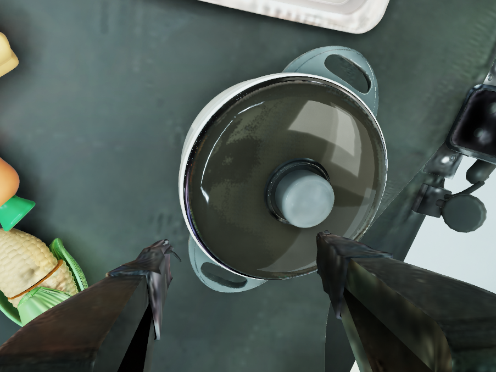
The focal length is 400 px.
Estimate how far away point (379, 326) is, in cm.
11.6
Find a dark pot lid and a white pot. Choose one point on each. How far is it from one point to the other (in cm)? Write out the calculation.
Dark pot lid: at (274, 200), depth ≈ 20.2 cm
White pot: at (301, 65), depth ≈ 20.4 cm
Offset in the image plane ≈ 7.0 cm
Depth offset = 20.4 - 20.2 = 0.2 cm
Total distance = sqrt(offset in the image plane^2 + depth offset^2) = sqrt(7.0^2 + 0.2^2) = 7.0 cm
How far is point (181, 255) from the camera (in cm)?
28.3
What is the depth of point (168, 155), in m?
0.256
